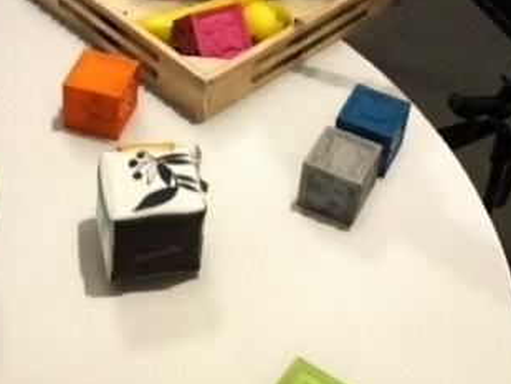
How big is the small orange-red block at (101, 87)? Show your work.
True size ≈ 7.4 cm
Opposite edges: (90, 133), (109, 54)
Size in the image = √((109 - 90)² + (133 - 54)²) = 81 px
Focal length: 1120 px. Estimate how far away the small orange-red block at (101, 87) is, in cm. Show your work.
Depth = focal length · true size / size in the image = 1120 · 7.4 / 81 = 102.3 cm
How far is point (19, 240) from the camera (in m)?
0.921
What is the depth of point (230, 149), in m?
1.035
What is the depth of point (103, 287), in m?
0.895
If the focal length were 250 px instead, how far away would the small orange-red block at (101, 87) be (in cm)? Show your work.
Depth = focal length · true size / size in the image = 250 · 7.4 / 81 = 22.8 cm
